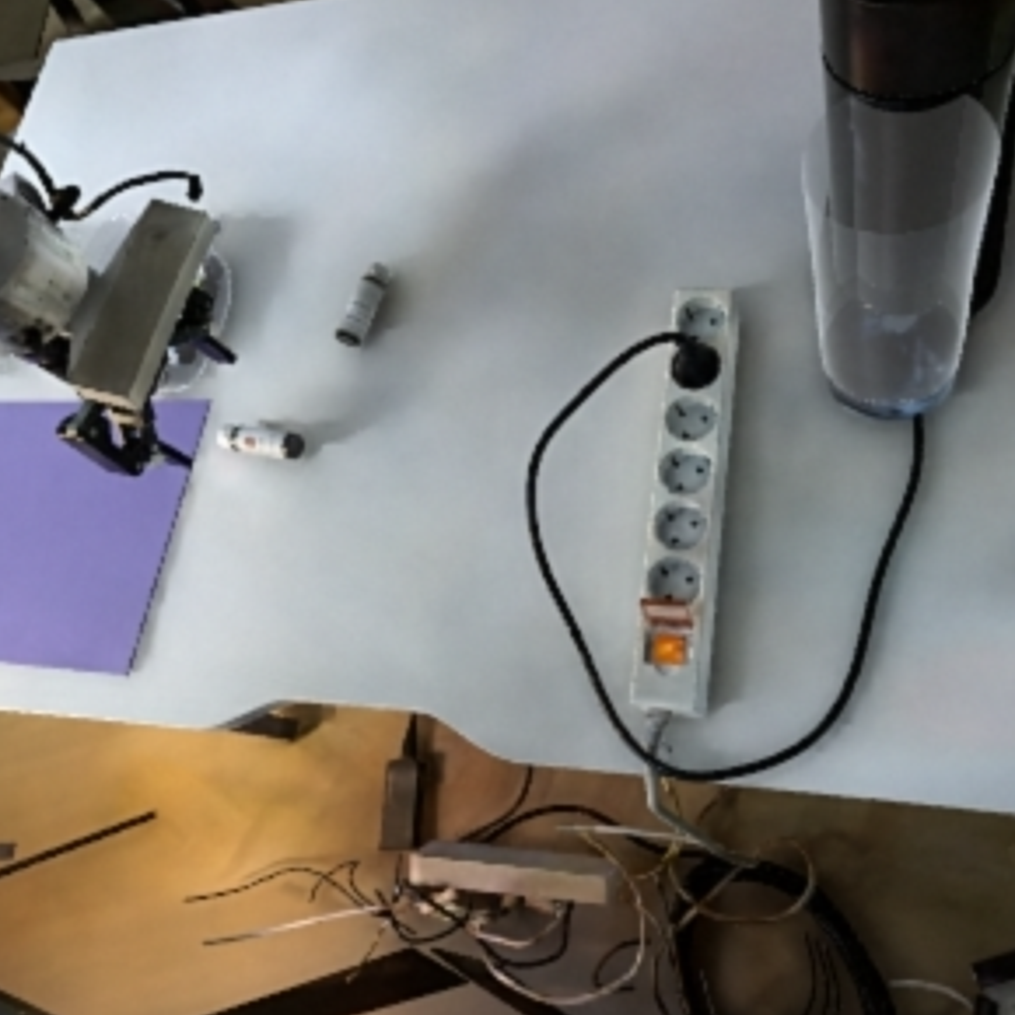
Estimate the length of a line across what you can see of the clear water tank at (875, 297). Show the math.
Real size: about 9.1 cm
Opposite edges: (816, 302), (972, 290)
Size in pixels = sqrt((972 - 816)^2 + (302 - 290)^2) = 156 px
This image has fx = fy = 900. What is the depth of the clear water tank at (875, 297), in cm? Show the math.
Distance = focal length * real size / size in pixels = 900 * 9.1 / 156 = 52.5 cm
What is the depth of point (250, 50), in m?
1.019
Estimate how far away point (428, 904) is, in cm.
131.3
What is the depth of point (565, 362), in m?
0.762
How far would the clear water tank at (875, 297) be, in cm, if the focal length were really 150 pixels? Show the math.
Distance = focal length * real size / size in pixels = 150 * 9.1 / 156 = 8.8 cm
